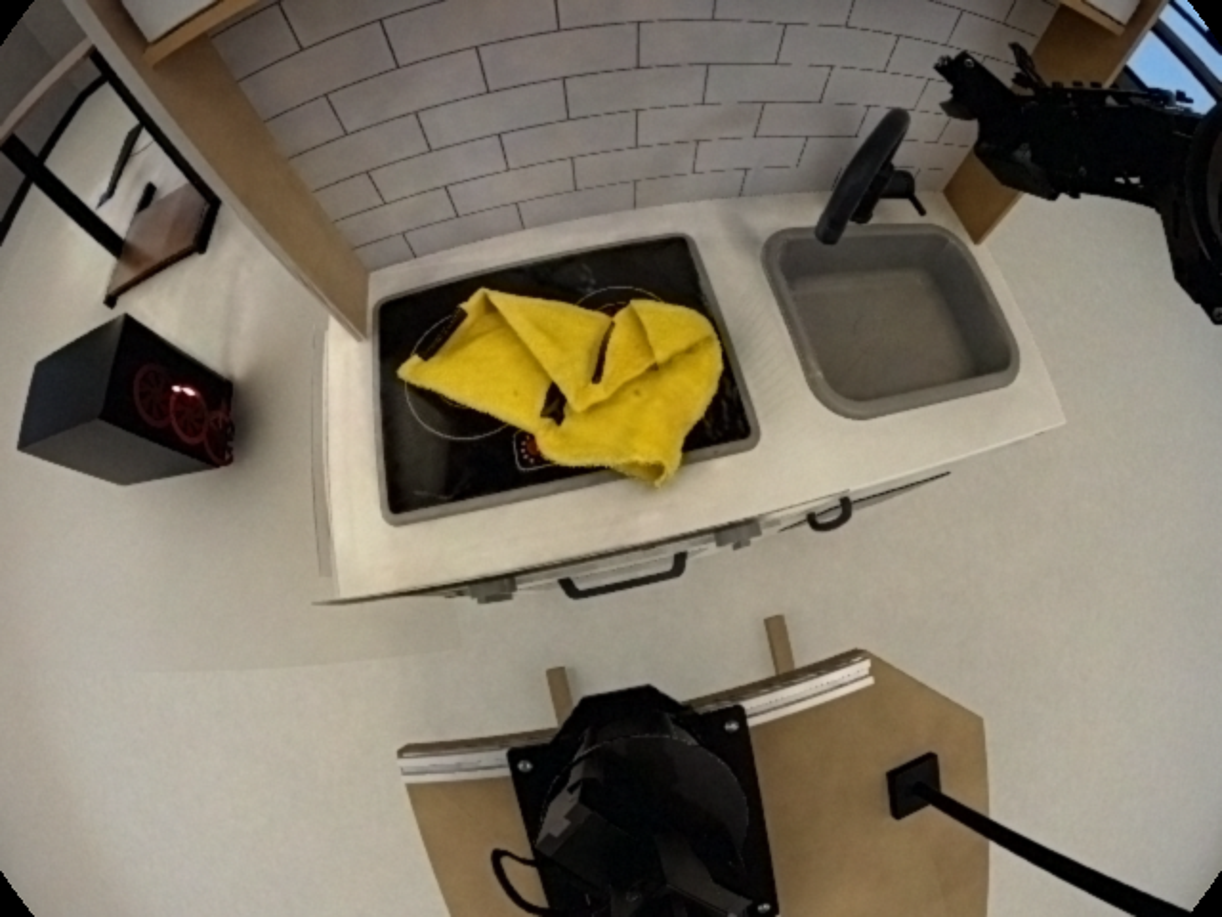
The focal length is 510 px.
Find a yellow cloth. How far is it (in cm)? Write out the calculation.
Position in the image: (503, 373)
Edges: (540, 452), (575, 305)
Span in the image = √((575 - 540)² + (452 - 305)²) = 151 px
Physical span ≈ 10.9 cm
Distance from the camera = focal length · physical span / span in the image = 510 · 10.9 / 151 = 36.8 cm
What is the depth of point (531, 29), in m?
0.223
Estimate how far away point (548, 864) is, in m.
0.202
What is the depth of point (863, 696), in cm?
31.5
